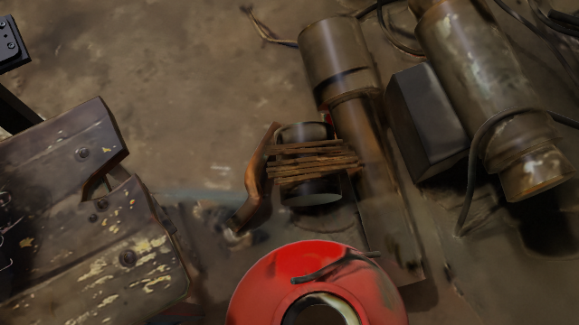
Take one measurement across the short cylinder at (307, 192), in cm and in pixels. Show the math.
True size ≈ 13.1 cm
Edges: (280, 197), (341, 187)
Size in pixels = √((341 − 280)² + (197 − 187)²) = 62 px
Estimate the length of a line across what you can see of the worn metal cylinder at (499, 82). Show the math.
True size ≈ 15.6 cm
Edges: (454, 108), (525, 69)
Size in pixels = √((525 − 454)² + (108 − 69)²) = 81 px
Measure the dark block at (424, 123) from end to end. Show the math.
True size ≈ 23.9 cm
Edges: (400, 71), (445, 169)
Size in pixels = √((445 − 400)² + (169 − 71)²) = 108 px
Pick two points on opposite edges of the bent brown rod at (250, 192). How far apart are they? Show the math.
True size ≈ 27.0 cm
Edges: (236, 231), (277, 121)
Size in pixels = √((277 − 236)² + (231 − 121)²) = 117 px
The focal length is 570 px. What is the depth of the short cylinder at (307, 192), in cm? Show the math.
Depth = focal length × true size / size in pixels = 570 × 13.1 / 62 = 120.4 cm
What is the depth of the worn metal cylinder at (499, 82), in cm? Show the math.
Depth = focal length × true size / size in pixels = 570 × 15.6 / 81 = 109.8 cm
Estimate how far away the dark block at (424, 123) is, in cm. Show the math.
Depth = focal length × true size / size in pixels = 570 × 23.9 / 108 = 126.1 cm
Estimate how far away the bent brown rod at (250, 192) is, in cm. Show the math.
Depth = focal length × true size / size in pixels = 570 × 27.0 / 117 = 131.5 cm
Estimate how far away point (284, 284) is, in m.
0.977
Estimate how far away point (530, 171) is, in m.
1.068
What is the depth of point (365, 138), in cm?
121.1
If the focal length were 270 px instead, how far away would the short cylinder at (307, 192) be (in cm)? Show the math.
Depth = focal length × true size / size in pixels = 270 × 13.1 / 62 = 57.0 cm
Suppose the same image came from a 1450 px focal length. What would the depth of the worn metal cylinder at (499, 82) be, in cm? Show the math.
Depth = focal length × true size / size in pixels = 1450 × 15.6 / 81 = 279.3 cm
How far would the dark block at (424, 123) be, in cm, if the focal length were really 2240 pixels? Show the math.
Depth = focal length × true size / size in pixels = 2240 × 23.9 / 108 = 495.7 cm
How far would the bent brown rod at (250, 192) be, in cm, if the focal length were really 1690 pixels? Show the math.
Depth = focal length × true size / size in pixels = 1690 × 27.0 / 117 = 390.0 cm
